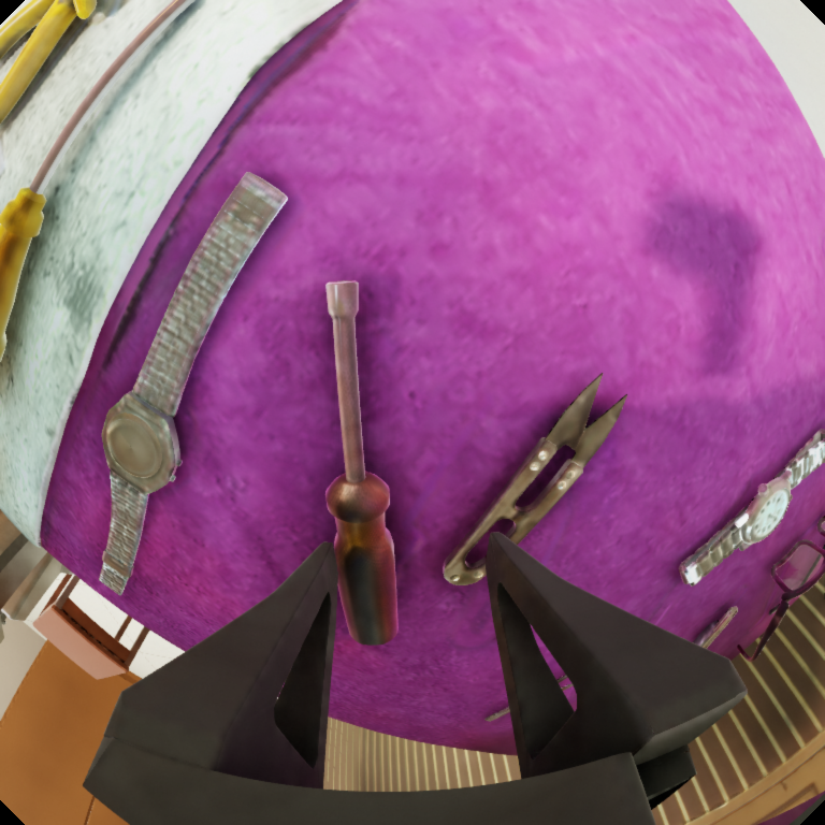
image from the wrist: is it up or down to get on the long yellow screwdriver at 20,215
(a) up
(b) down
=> (a) up
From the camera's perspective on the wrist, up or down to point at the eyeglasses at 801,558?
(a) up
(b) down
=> (b) down
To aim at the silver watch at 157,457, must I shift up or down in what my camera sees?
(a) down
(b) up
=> (b) up
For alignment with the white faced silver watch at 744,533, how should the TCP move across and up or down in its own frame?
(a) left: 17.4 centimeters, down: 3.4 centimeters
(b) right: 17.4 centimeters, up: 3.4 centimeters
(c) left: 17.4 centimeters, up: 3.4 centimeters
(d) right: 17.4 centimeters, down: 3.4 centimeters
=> (d) right: 17.4 centimeters, down: 3.4 centimeters
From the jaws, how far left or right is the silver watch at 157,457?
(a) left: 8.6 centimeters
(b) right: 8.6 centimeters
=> (a) left: 8.6 centimeters
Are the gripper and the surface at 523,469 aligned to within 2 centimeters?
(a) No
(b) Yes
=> (a) No
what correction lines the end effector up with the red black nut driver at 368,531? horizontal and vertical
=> Left: 1.3 centimeters, up: 0.2 centimeters
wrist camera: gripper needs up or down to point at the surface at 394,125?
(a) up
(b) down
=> (a) up
